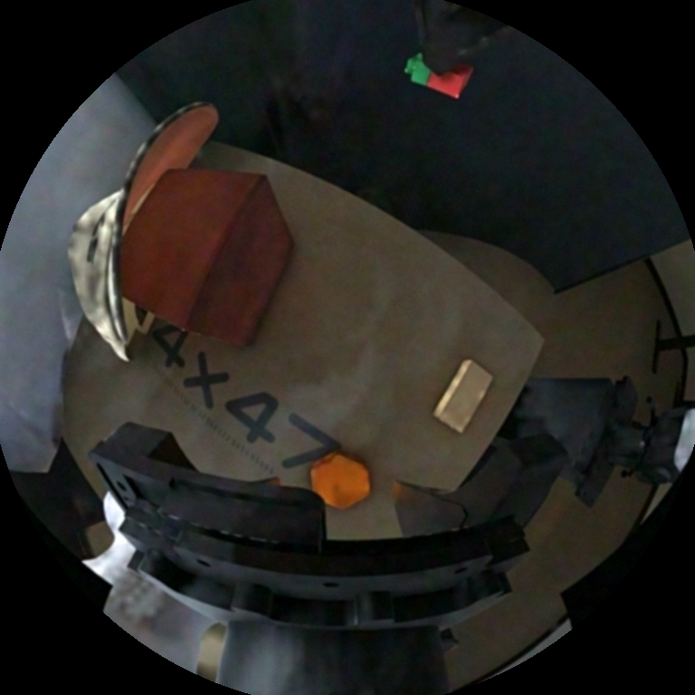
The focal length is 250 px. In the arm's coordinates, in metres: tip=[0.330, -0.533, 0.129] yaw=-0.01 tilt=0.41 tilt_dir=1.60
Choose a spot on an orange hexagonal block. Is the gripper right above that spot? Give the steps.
Orange hexagonal block: at (340, 484)
Going straight down, the gripper lands at: (338, 462)
Error right in the picture ≈ 0.002 m
Error up in the picture ≈ -0.021 m
Picture right, in the arm's axes = (cos(yaw), sin(yaw)) = (cos(-0.01), sin(-0.01)) = (1.000, -0.010)
Picture up, in the arm's axes = (-sin(yaw), cos(yaw)) = (0.010, 1.000)
Move = error right × picture right + error up × picture up = 0.002 × (1.000, -0.010) + (-0.021) × (0.010, 1.000) = (0.002, -0.021) m
Goal = tip + move = (0.330, -0.533) + (0.002, -0.021) = (0.332, -0.554) m
Distance to move = √(0.002² + (-0.021)²) = 0.021 m
Lined up (within 0.02 m)? 0.021 ≥ 0.02, so no
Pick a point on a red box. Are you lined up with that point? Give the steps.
Red box: at (201, 252)
Going straight down, the gripper lands at: (338, 462)
Error right in the picture ≈ -0.078 m
Error up in the picture ≈ 0.138 m
Picture right, in the arm's axes = (cos(yaw), sin(yaw)) = (cos(-0.01), sin(-0.01)) = (1.000, -0.010)
Picture up, in the arm's axes = (-sin(yaw), cos(yaw)) = (0.010, 1.000)
Move = error right × picture right + error up × picture up = -0.078 × (1.000, -0.010) + 0.138 × (0.010, 1.000) = (-0.077, 0.139) m
Goal = tip + move = (0.330, -0.533) + (-0.077, 0.139) = (0.253, -0.394) m
Distance to move = √((-0.077)² + 0.139²) = 0.159 m
Lined up (within 0.02 m)? 0.159 ≥ 0.02, so no
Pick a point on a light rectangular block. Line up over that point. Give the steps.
Light rectangular block: at (465, 396)
Going straight down, the gripper lands at: (338, 462)
Error right in the picture ≈ 0.107 m
Error up in the picture ≈ 0.054 m
Picture right, in the arm's axes = (cos(yaw), sin(yaw)) = (cos(-0.01), sin(-0.01)) = (1.000, -0.010)
Picture up, in the arm's axes = (-sin(yaw), cos(yaw)) = (0.010, 1.000)
Move = error right × picture right + error up × picture up = 0.107 × (1.000, -0.010) + 0.054 × (0.010, 1.000) = (0.108, 0.053) m
Goal = tip + move = (0.330, -0.533) + (0.108, 0.053) = (0.438, -0.480) m
Distance to move = √(0.108² + 0.053²) = 0.120 m
Lined up before the move (within 0.02 m)? 0.120 ≥ 0.02, so no
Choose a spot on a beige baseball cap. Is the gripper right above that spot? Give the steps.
Beige baseball cap: at (93, 256)
Going straight down, the gripper lands at: (338, 462)
Error right in the picture ≈ -0.184 m
Error up in the picture ≈ 0.149 m
Picture right, in the arm's axes = (cos(yaw), sin(yaw)) = (cos(-0.01), sin(-0.01)) = (1.000, -0.010)
Picture up, in the arm's axes = (-sin(yaw), cos(yaw)) = (0.010, 1.000)
Move = error right × picture right + error up × picture up = -0.184 × (1.000, -0.010) + 0.149 × (0.010, 1.000) = (-0.183, 0.151) m
Goal = tip + move = (0.330, -0.533) + (-0.183, 0.151) = (0.147, -0.382) m
Distance to move = √((-0.183)² + 0.151²) = 0.237 m
Lined up (within 0.02 m)? 0.237 ≥ 0.02, so no
